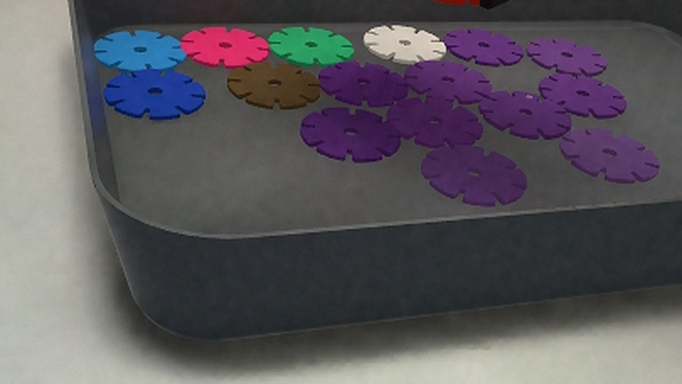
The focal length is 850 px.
Give me the direct distance from the spot at pixel [315, 224] to the purple snowflake block at [467, 127]. (Unit: m) Return JSON.
=> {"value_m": 0.079}
The purple snowflake block at [467, 127] is how far from the camera (m)? Return JSON.
=> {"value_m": 0.285}
Please compute the straight-line distance between the spot at pixel [138, 127] and the blue snowflake block at [127, 86]. (Unit: m) Return JSON.
=> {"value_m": 0.023}
Let me know the depth of the blue snowflake block at [127, 86]. (Unit: m) Return JSON.
=> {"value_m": 0.279}
How far away from the viewer does the spot at pixel [315, 224] sit (m)? Return JSON.
=> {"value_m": 0.232}
If I'm looking through this camera, how far away is the spot at pixel [602, 184] (m)? Return JSON.
=> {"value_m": 0.268}
Depth reading at the spot at pixel [138, 127] (m)? Return JSON.
=> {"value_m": 0.263}
